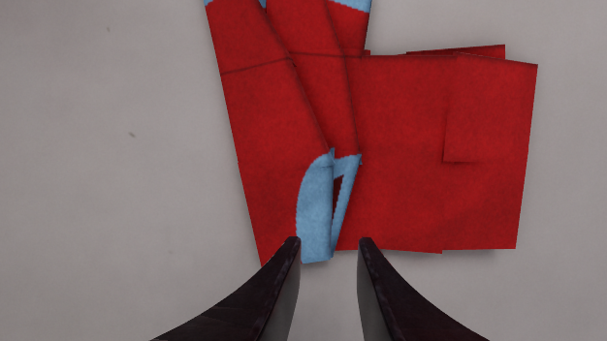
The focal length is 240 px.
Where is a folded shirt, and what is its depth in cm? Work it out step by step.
Position in the image: (460, 159)
Opposite edges: (229, 115), (535, 93)
Size in pixels = √((535 - 229)² + (115 - 93)²) = 307 px
Actual size ≈ 24.5 cm
Depth = focal length × actual size / size in pixels = 240 × 24.5 / 307 = 19.2 cm
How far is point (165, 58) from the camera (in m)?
0.183
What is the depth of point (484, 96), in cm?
18.7
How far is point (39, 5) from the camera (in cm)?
17.0
